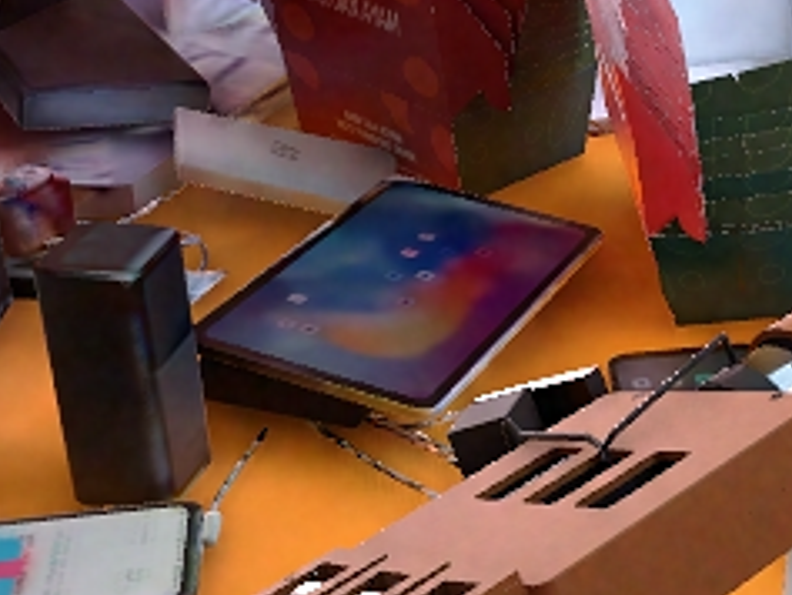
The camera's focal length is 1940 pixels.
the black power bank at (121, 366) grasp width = 3 inches
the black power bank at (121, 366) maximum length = 5 inches
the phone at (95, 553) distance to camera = 35 inches
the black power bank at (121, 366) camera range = 35 inches
